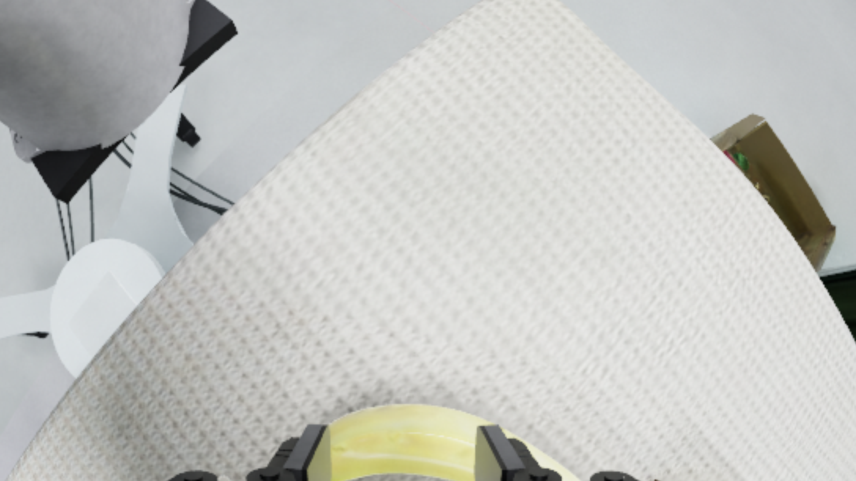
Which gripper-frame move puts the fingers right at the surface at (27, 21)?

Left: 18.3 cm; up: 18.4 cm; forward: 1.8 cm

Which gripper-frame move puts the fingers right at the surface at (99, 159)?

Left: 20.6 cm; up: 13.4 cm; forward: 13.1 cm

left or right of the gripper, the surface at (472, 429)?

Right

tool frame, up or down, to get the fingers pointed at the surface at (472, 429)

Down

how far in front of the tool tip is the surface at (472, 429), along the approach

8.0 cm

